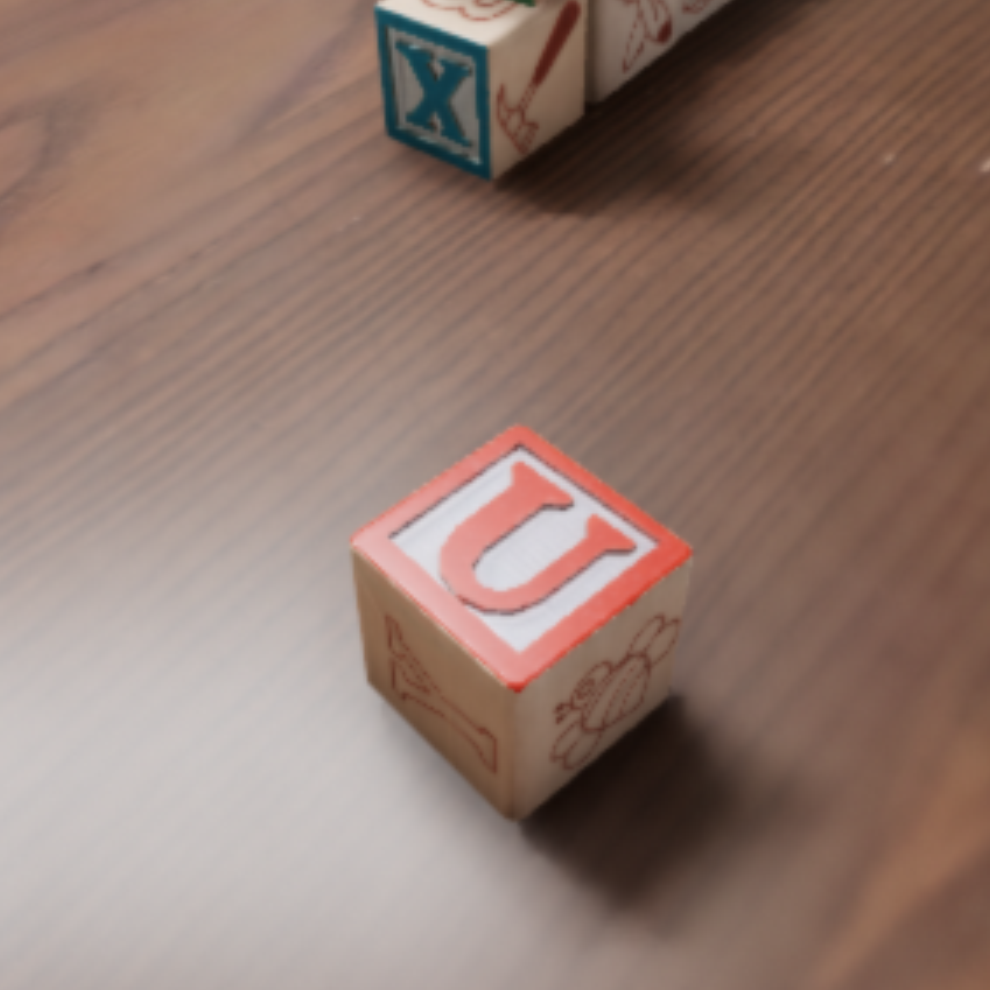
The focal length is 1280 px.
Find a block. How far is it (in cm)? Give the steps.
Position in the image: (481, 99)
Edge pixels: (381, 76), (584, 81)
Span in pixels = sqrt((584 - 381)^2 + (81 - 76)^2) = 203 px
Real span ≈ 4.1 cm
Distance from the camera = focal length * real span / span in pixels = 1280 * 4.1 / 203 = 25.9 cm
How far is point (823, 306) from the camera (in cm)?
21.9
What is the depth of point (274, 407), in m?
0.214
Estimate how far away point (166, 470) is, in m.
0.207
